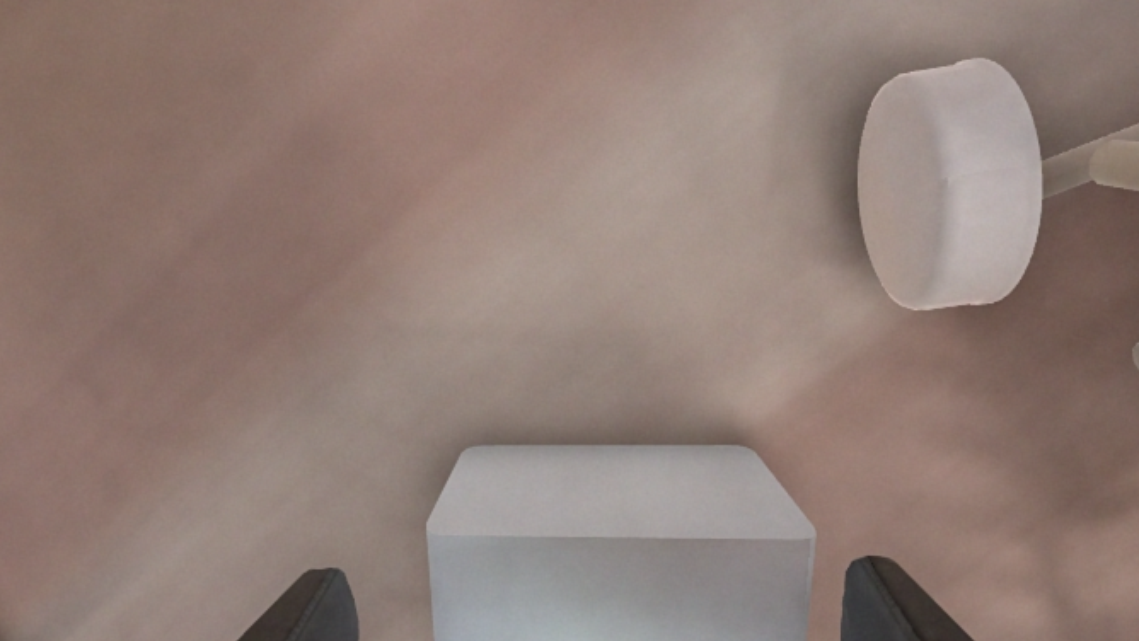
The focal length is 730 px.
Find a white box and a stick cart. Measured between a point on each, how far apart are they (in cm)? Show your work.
White box: pixel (592, 561), depth ≈ 9.5 cm
Stick cart: pixel (950, 125), depth ≈ 8.3 cm
Gap across the image ≈ 6.7 cm
Depth gap = 9.5 − 8.3 = 1.2 cm
Total distance = √(gap across the image² + depth gap²) = √(6.7² + 1.2²) = 6.8 cm
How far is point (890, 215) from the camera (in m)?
0.098
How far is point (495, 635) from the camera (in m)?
0.099
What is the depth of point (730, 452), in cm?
12.1
